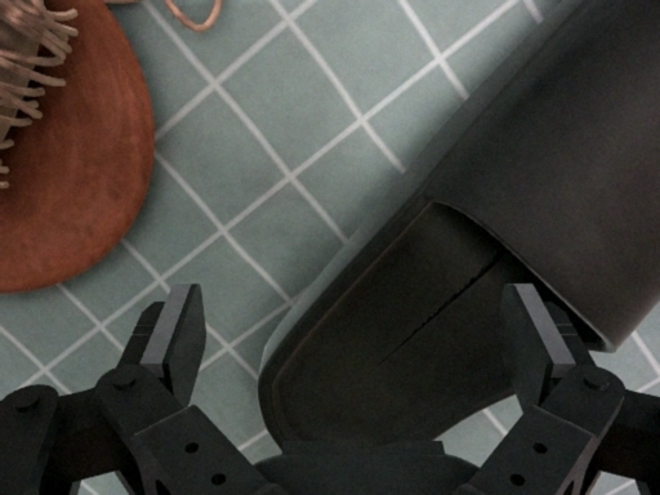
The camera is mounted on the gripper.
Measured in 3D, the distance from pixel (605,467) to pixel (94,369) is 23.8 centimetres.
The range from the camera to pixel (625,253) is 20.2 centimetres.
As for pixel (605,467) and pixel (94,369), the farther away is pixel (94,369).
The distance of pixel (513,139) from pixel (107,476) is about 26.3 centimetres.
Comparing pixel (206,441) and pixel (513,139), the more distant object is pixel (513,139).
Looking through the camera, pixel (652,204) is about 20.1 centimetres away.
